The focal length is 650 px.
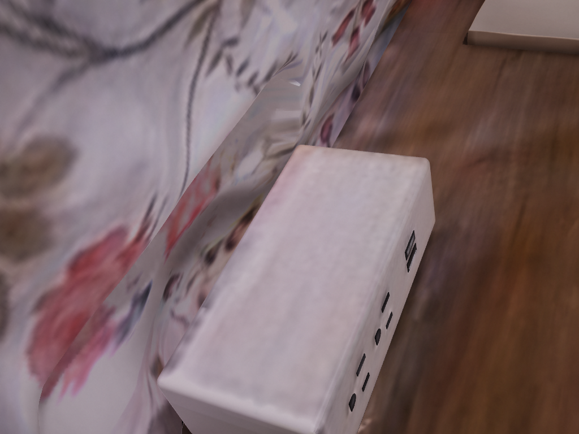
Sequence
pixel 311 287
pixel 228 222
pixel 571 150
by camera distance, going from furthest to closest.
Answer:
pixel 228 222 → pixel 571 150 → pixel 311 287

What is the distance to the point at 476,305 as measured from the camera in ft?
0.951

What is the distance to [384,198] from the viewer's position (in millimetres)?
282

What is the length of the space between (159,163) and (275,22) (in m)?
0.093

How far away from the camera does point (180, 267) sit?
359 millimetres

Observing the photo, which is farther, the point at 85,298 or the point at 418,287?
the point at 418,287

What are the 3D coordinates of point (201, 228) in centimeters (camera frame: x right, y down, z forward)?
(-4.9, 0.6, 35.7)

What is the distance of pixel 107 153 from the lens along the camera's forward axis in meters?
0.211

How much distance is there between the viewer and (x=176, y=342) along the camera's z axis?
369 mm

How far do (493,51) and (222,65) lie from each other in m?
0.225

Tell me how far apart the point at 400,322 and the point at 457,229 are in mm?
62

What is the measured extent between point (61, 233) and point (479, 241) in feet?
0.648

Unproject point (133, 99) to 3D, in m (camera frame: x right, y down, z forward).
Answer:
(-0.054, -0.040, 0.222)

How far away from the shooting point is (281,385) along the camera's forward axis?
229 mm

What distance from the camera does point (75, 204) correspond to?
20.6 centimetres

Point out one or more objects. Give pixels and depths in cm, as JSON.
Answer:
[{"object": "white power socket box", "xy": [280, 335], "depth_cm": 24.4}]

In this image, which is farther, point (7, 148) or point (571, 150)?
point (571, 150)

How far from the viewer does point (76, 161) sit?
20.2 cm
